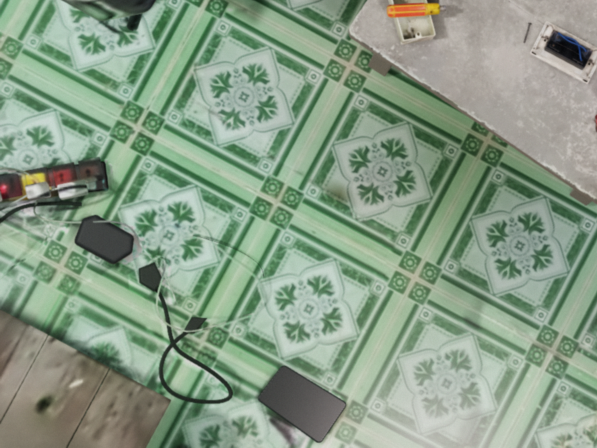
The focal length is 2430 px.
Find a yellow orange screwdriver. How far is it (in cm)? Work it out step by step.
Location: (398, 9)
Edges: (386, 11), (446, 8)
Size in pixels = sqrt((446 - 386)^2 + (11 - 8)^2) = 60 px
Actual size: about 10.9 cm
Depth = focal length * actual size / size in pixels = 2430 * 10.9 / 60 = 441.4 cm
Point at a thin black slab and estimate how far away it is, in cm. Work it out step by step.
Location: (313, 405)
Edges: (271, 379), (333, 424)
Size in pixels = sqrt((333 - 271)^2 + (424 - 379)^2) = 77 px
Actual size: about 14.5 cm
Depth = focal length * actual size / size in pixels = 2430 * 14.5 / 77 = 457.6 cm
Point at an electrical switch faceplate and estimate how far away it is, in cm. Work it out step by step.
Location: (550, 44)
Edges: (537, 37), (595, 67)
Size in pixels = sqrt((595 - 537)^2 + (67 - 37)^2) = 65 px
Actual size: about 11.9 cm
Depth = focal length * actual size / size in pixels = 2430 * 11.9 / 65 = 444.9 cm
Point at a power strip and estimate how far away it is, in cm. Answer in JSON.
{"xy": [62, 176], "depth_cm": 455.7}
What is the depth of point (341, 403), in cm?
460.9
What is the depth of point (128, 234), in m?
4.555
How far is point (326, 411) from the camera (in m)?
4.605
